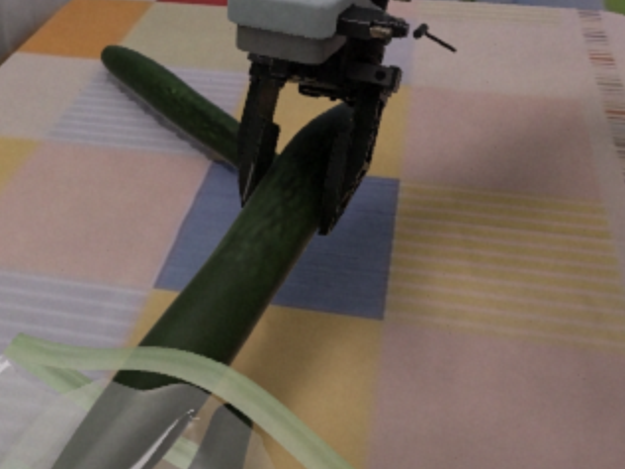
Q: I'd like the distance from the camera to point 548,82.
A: The depth is 0.679 m.
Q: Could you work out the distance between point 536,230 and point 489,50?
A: Looks like 0.269 m.
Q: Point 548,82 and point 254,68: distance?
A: Around 0.374 m.
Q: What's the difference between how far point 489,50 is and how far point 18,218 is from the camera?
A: Depth difference is 0.214 m.
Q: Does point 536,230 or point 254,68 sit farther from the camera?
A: Point 536,230 is deeper.
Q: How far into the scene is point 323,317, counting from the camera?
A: About 0.449 m from the camera.
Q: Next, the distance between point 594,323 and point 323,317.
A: Around 0.155 m.
